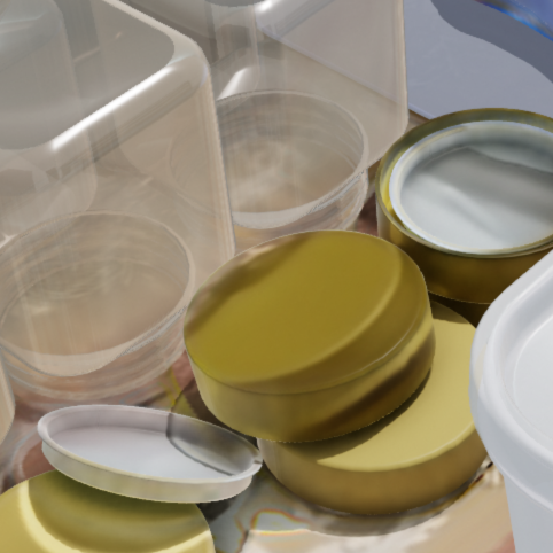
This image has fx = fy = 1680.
The white liner at x=227, y=461 lies at a distance from the stacked gold lid at x=353, y=355 of about 0.041m.
Seen from the camera, the spot at pixel x=412, y=193 lies at a depth of 0.417m.
A string stretched from the spot at pixel x=324, y=344 to the spot at pixel x=351, y=406 would measure 0.016m.
The camera sees the stacked gold lid at x=353, y=355 at a depth of 0.367m.
